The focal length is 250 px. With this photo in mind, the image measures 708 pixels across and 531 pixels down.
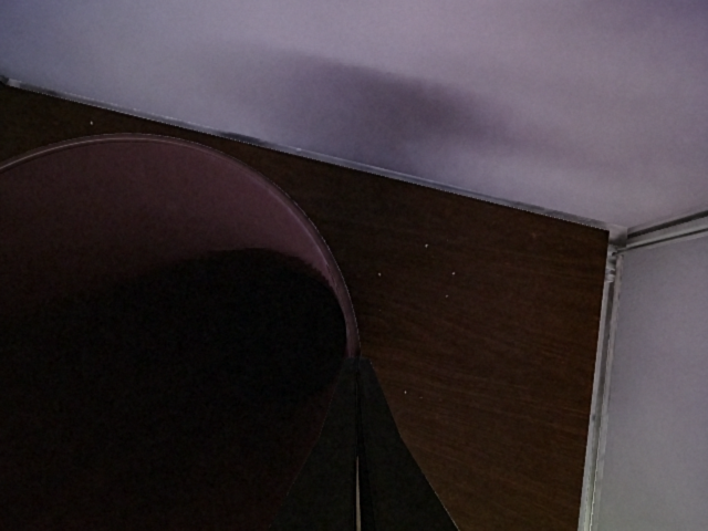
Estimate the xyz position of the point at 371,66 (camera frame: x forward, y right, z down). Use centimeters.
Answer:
(26.9, 1.8, -21.0)

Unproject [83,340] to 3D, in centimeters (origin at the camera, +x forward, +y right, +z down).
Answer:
(19.9, -21.2, 5.8)

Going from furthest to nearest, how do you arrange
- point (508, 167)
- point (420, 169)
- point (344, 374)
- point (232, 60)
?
point (420, 169) > point (508, 167) > point (232, 60) > point (344, 374)

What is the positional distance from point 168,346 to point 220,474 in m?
0.14

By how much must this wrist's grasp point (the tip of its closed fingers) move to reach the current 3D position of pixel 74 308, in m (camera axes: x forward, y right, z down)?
(0.093, -0.209, -0.007)

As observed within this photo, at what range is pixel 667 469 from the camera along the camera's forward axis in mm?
310

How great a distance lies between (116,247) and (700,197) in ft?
2.03

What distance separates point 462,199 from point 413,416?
337mm

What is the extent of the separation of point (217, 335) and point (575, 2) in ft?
1.62

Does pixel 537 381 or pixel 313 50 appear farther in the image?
pixel 537 381

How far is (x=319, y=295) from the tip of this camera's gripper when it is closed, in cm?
29.5

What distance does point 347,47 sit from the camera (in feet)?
0.84

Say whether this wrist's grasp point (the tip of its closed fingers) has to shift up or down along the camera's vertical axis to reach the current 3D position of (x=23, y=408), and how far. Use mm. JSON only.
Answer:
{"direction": "down", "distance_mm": 52}

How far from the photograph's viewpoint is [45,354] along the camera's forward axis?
17.6 cm

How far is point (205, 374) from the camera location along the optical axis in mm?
324

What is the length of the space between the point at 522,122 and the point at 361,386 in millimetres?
338

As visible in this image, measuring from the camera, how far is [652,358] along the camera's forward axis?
1.172ft

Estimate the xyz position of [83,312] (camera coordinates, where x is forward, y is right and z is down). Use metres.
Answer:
(0.196, -0.208, 0.036)

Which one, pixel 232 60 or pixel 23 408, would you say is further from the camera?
pixel 232 60

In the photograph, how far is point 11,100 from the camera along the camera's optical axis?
1.558ft

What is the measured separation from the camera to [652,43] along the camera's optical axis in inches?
7.45

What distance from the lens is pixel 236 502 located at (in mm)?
175

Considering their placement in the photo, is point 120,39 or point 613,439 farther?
point 613,439

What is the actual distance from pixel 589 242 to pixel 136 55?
711 millimetres

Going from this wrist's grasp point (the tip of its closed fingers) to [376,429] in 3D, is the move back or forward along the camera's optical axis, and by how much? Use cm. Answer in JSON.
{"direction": "back", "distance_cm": 3.4}

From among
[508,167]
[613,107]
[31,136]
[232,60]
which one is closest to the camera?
[613,107]

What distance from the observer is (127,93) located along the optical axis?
442 millimetres
